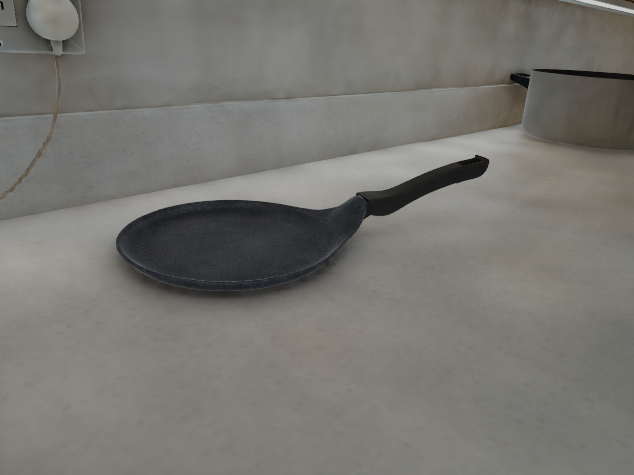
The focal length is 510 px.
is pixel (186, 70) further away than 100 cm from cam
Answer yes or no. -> no
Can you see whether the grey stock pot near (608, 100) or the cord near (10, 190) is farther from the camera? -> It would be the grey stock pot.
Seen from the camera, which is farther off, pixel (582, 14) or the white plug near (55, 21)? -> Pixel (582, 14) is further away.
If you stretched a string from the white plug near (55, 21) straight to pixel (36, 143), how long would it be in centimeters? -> Around 12.4 cm, point to point.
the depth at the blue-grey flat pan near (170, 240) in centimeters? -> 48.4 cm or so.
